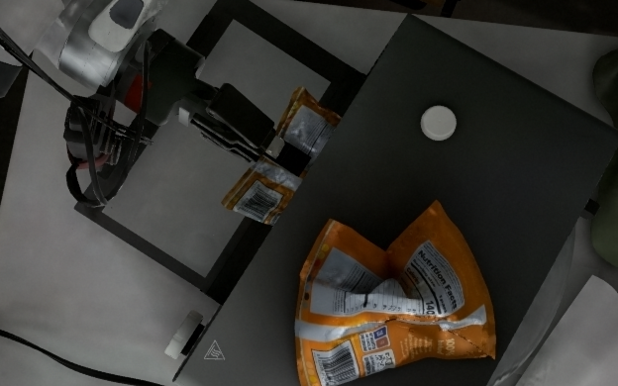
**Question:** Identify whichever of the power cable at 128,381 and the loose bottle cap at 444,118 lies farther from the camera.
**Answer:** power cable

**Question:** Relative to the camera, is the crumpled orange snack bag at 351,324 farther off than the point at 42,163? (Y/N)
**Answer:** N.

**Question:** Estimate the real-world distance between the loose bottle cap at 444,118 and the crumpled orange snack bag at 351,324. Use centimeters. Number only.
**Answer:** 18.6

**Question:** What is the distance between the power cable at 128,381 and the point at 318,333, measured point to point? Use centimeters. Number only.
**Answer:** 26.5

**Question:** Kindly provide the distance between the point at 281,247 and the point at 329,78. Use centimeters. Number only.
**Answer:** 27.0

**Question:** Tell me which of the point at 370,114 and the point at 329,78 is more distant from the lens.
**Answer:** point at 329,78

